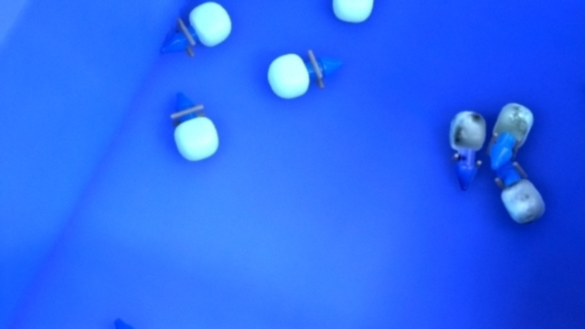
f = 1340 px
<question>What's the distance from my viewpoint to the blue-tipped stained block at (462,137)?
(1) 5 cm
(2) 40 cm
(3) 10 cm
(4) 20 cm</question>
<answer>(2) 40 cm</answer>
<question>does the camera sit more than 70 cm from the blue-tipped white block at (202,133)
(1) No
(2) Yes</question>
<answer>(1) No</answer>
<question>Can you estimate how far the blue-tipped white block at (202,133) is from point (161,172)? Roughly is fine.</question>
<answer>2 cm</answer>
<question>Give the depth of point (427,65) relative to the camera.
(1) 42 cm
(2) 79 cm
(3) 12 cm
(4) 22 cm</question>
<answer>(1) 42 cm</answer>
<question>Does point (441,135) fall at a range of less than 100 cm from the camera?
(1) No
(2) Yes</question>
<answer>(2) Yes</answer>
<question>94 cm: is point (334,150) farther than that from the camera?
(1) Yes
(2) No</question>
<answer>(2) No</answer>
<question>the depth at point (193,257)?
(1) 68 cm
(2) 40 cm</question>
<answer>(2) 40 cm</answer>
